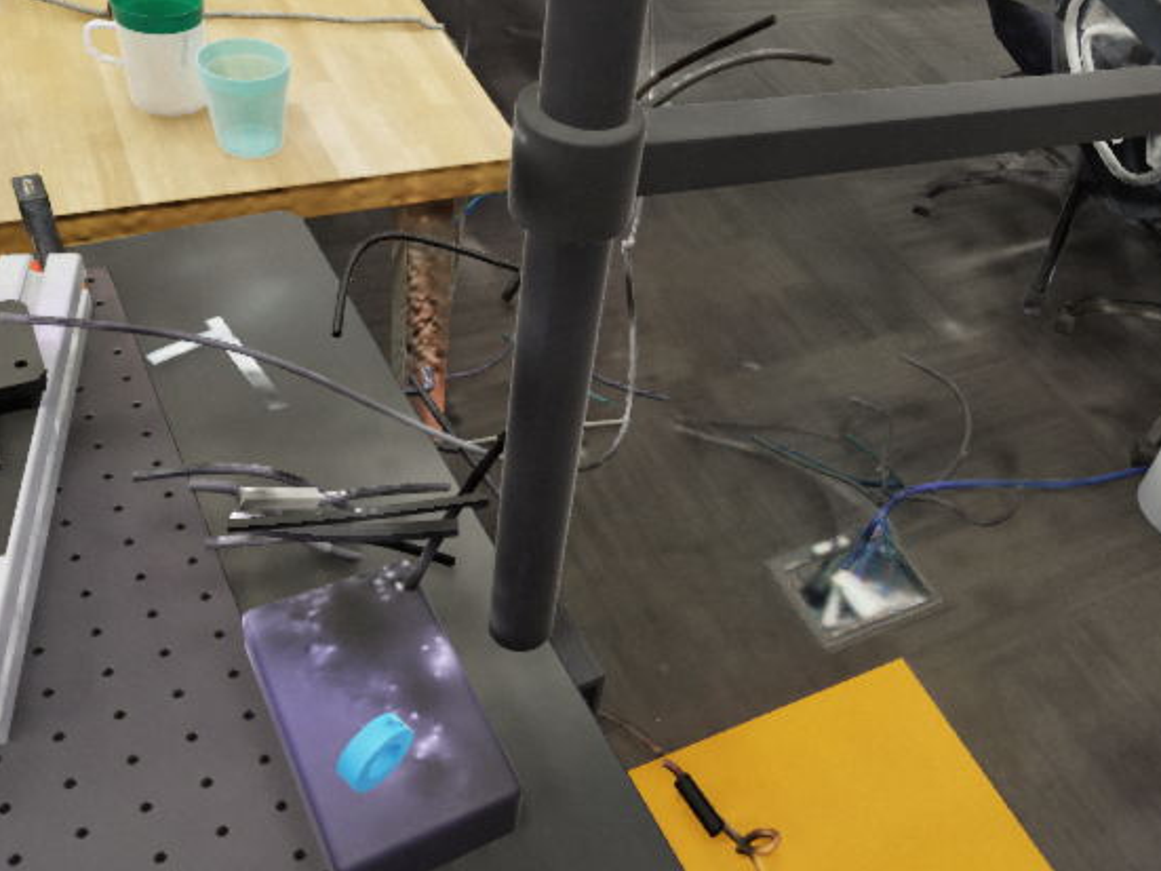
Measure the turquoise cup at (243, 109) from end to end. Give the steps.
Physical span ~ 10.5 cm
Endpoints: (243, 37), (243, 158)
Apparent span = 158 - 37 = 121 px
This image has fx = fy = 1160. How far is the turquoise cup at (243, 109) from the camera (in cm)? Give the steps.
Depth = focal length * physical span / apparent span = 1160 * 10.5 / 121 = 100.7 cm
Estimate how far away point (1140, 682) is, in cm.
168.3
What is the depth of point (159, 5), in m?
1.047
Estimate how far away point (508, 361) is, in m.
1.947
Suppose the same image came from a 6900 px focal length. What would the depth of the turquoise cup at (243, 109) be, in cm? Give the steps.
Depth = focal length * physical span / apparent span = 6900 * 10.5 / 121 = 598.8 cm
